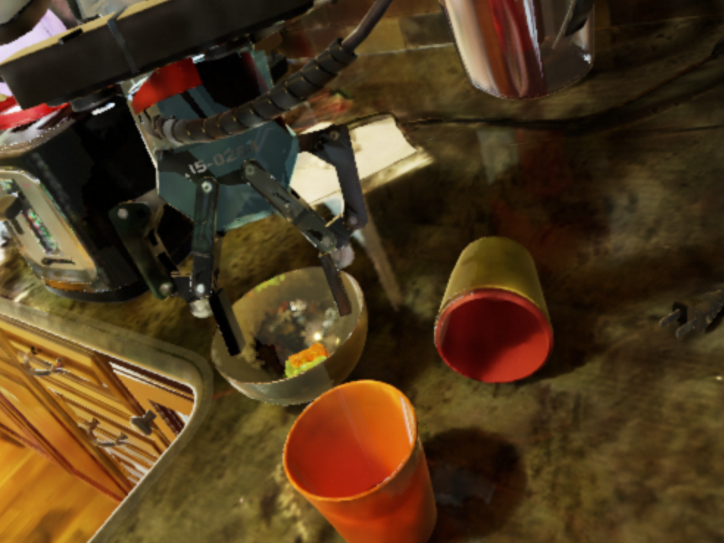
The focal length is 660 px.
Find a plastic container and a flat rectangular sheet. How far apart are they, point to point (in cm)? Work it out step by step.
Plastic container: at (381, 518), depth ≈ 33.7 cm
Flat rectangular sheet: at (389, 149), depth ≈ 76.0 cm
Gap in the image plane ≈ 26.7 cm
Depth gap = 76.0 − 33.7 = 42.3 cm
Distance = √(gap in the image plane² + depth gap²) = √(26.7² + 42.3²) = 50.0 cm
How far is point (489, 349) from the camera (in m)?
0.47
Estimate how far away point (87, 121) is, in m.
0.64
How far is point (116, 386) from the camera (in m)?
0.80
